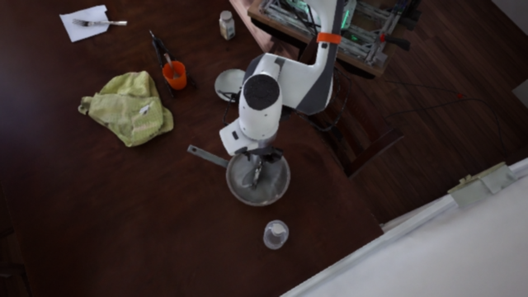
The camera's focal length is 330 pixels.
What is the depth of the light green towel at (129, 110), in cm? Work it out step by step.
True size ≈ 21.3 cm
Opposite edges: (103, 125), (159, 94)
Size in pixels = √((159 - 103)² + (125 - 94)²) = 64 px
Depth = focal length × true size / size in pixels = 330 × 21.3 / 64 = 109.8 cm
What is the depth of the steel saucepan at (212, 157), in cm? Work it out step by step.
True size ≈ 13.2 cm
Opposite edges: (188, 147), (228, 164)
Size in pixels = √((228 - 188)² + (164 - 147)²) = 43 px
Depth = focal length × true size / size in pixels = 330 × 13.2 / 43 = 101.3 cm
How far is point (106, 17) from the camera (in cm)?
131.2
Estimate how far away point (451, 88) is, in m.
2.146
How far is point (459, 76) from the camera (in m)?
2.185
